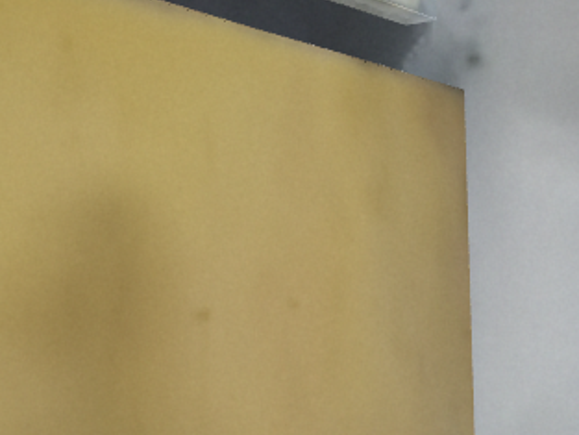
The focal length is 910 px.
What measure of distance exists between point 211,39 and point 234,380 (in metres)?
0.108

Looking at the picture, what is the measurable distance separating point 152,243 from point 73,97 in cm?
4.9

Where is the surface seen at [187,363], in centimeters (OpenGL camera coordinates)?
(-3.1, -4.4, -27.3)

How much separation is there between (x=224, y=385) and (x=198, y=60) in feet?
0.334

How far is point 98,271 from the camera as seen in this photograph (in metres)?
0.246

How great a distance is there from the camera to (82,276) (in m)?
0.241

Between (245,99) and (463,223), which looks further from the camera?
(463,223)

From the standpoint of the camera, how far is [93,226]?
0.802 ft

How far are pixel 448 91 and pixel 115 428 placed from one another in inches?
9.30

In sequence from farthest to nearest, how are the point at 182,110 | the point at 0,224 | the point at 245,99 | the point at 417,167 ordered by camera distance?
the point at 417,167, the point at 245,99, the point at 182,110, the point at 0,224

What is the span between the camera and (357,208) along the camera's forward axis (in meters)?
0.353

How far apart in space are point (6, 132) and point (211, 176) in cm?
7.7

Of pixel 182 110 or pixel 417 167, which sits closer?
pixel 182 110

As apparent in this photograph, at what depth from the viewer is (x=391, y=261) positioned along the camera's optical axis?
0.372 metres

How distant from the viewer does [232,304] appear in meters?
0.291

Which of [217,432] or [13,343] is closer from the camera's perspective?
[13,343]

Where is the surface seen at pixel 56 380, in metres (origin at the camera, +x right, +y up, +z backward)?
(-0.060, -0.042, -0.233)

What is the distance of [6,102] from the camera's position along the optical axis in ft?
0.731

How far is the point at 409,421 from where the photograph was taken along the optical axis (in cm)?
38.2

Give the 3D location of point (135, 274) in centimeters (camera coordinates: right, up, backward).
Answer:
(-4.3, -1.6, -25.7)

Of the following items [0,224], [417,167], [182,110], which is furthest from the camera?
[417,167]

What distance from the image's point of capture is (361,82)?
357mm

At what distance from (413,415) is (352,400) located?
4.9 centimetres
